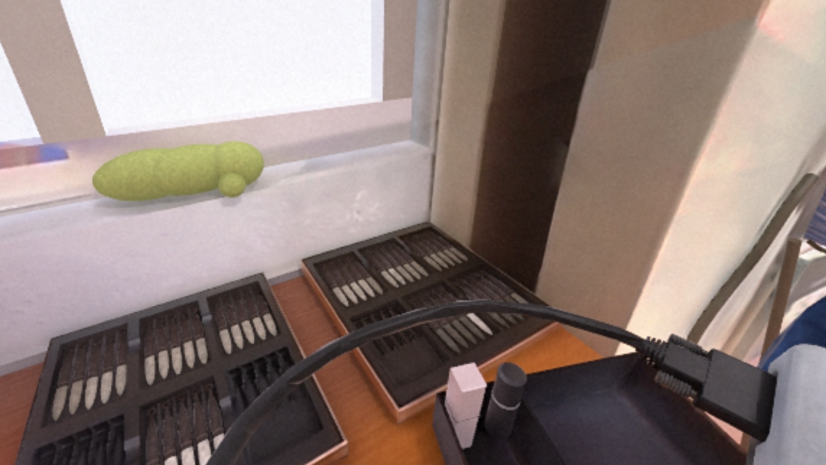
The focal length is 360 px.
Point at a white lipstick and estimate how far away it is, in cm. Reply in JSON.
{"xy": [459, 399], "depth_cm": 26.1}
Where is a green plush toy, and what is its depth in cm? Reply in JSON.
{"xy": [202, 169], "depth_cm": 39.5}
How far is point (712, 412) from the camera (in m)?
0.114
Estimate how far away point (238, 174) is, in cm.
40.8
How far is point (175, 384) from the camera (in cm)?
32.8
